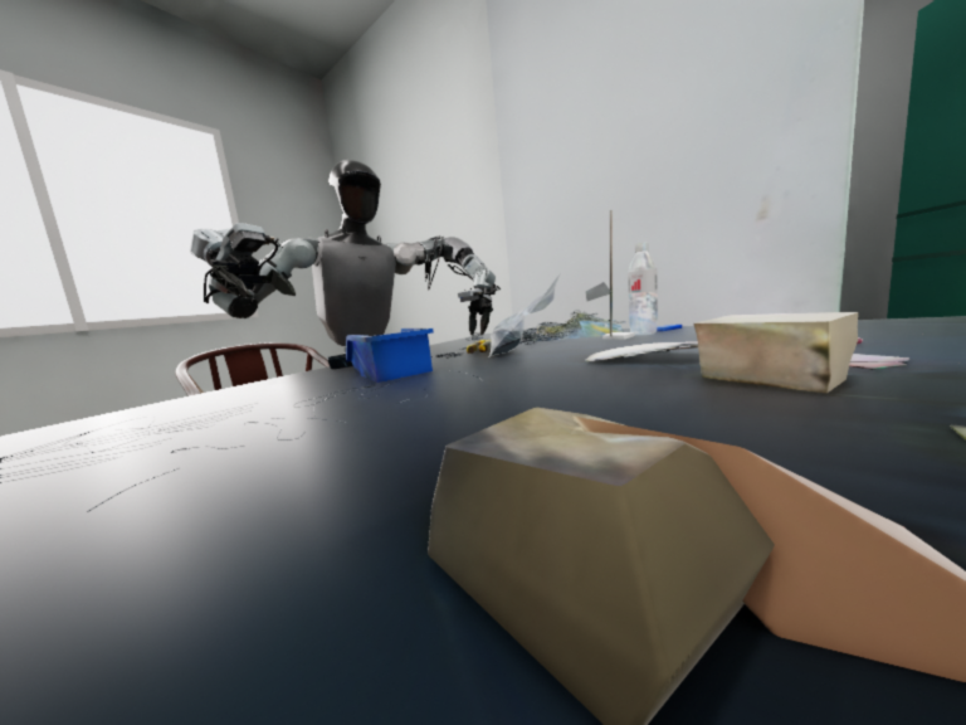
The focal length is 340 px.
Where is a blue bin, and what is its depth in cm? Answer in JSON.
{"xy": [377, 355], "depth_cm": 58.4}
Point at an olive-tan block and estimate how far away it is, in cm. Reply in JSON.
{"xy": [565, 511], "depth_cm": 10.9}
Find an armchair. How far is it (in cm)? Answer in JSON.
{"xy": [243, 358], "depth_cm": 165.9}
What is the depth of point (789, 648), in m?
0.106
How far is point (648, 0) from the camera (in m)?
1.503
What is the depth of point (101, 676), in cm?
11.9
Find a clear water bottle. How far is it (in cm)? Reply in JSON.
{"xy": [640, 263], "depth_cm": 81.6}
